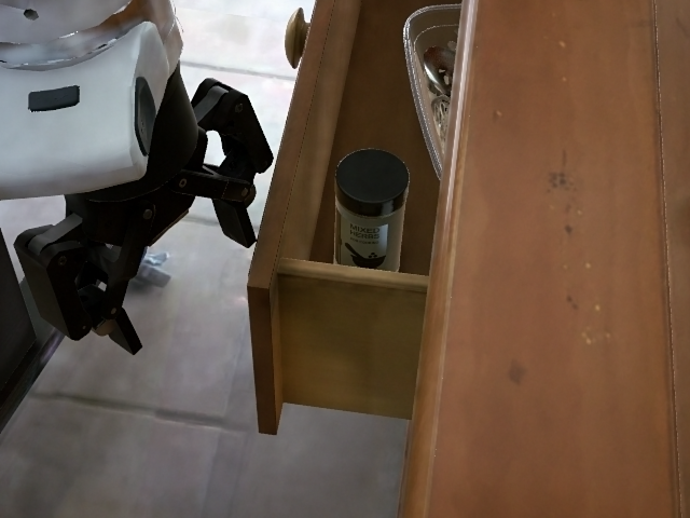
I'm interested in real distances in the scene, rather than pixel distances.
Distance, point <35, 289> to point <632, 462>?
approx 31.4 cm
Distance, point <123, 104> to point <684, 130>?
approx 23.3 cm
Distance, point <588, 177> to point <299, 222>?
approx 23.6 cm
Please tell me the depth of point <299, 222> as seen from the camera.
Its depth is about 64.3 cm.
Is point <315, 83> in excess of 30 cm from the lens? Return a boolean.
true
